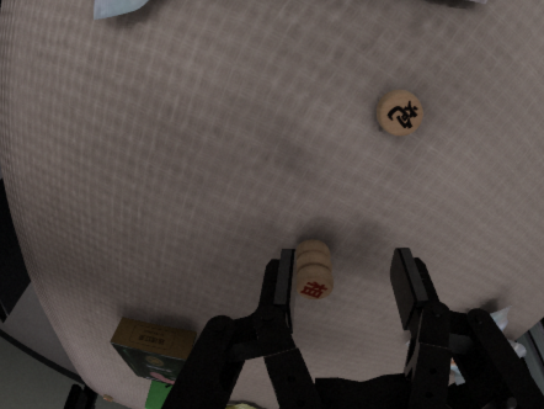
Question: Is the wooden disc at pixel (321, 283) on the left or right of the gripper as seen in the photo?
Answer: left

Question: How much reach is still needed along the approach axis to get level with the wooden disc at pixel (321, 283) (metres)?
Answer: around 0.016 m

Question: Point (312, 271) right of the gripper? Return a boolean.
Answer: false

